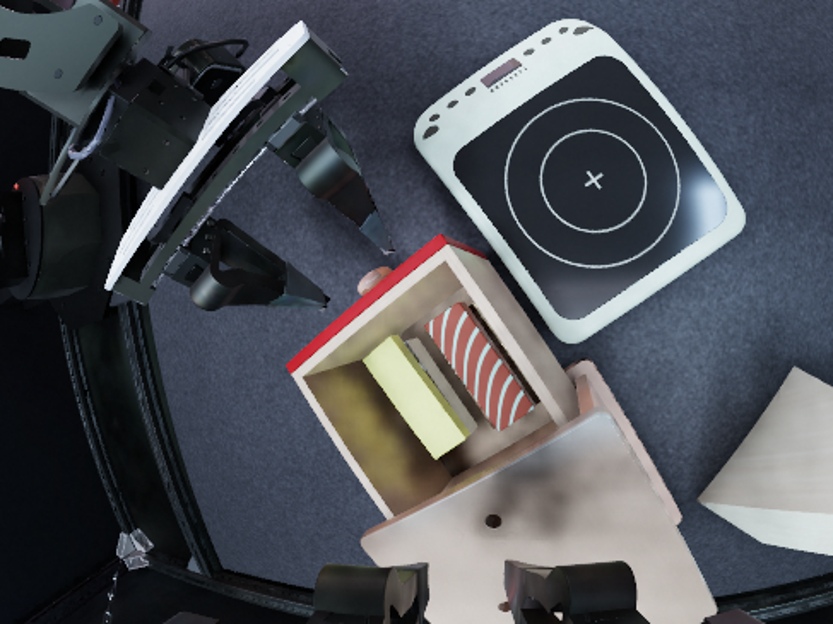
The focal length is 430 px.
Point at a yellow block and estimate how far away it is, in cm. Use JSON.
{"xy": [407, 388], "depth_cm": 26.2}
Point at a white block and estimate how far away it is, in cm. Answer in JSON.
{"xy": [425, 358], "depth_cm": 28.0}
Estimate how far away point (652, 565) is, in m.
0.181
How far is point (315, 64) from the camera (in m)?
0.122
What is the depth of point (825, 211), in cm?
20.5
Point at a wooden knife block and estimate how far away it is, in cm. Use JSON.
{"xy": [832, 505], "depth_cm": 14.7}
